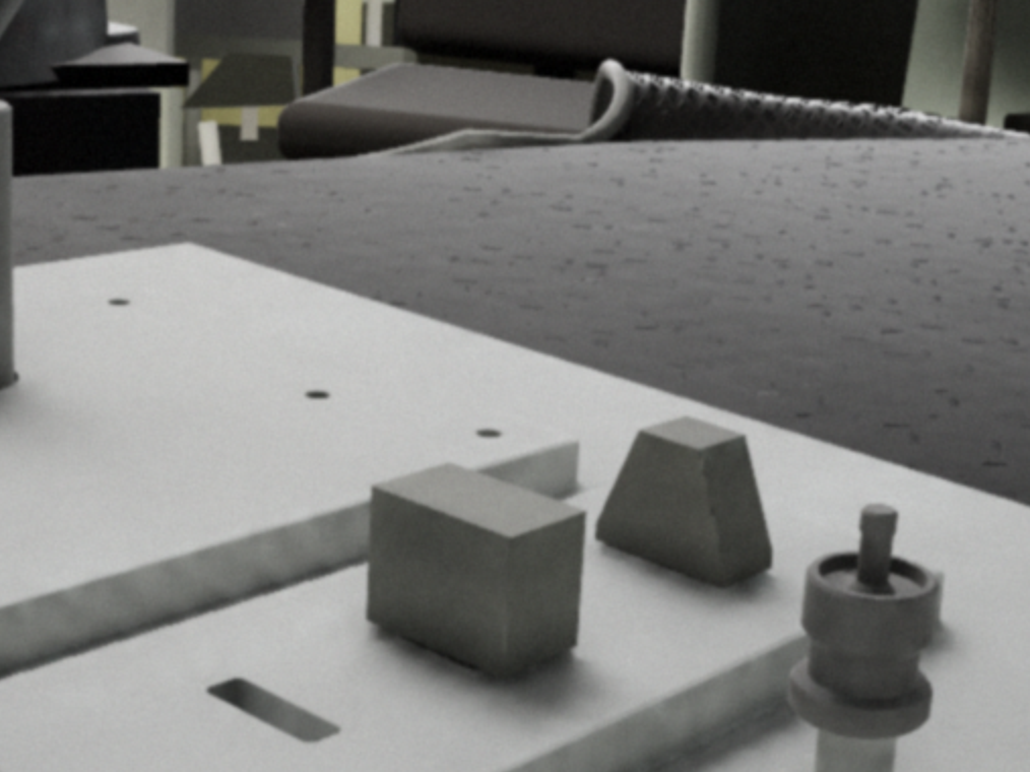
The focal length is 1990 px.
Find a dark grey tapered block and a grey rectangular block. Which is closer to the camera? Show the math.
Dark grey tapered block: pixel (693, 478), depth ~ 24.3 cm
Grey rectangular block: pixel (429, 547), depth ~ 21.6 cm
Comparison: 21.6 < 24.3
Closer: grey rectangular block
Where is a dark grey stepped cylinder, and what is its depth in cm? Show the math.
Position in the image: (874, 673)
Edges: (857, 737), (871, 504)
Size in the image = sqrt((871 - 857)**2 + (737 - 504)**2) = 233 px
Physical size ~ 2.3 cm
Depth = focal length * physical size / size in the image = 1990 * 2.3 / 233 = 19.6 cm
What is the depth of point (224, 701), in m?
0.204
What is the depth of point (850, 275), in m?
0.475
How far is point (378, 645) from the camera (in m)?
0.220
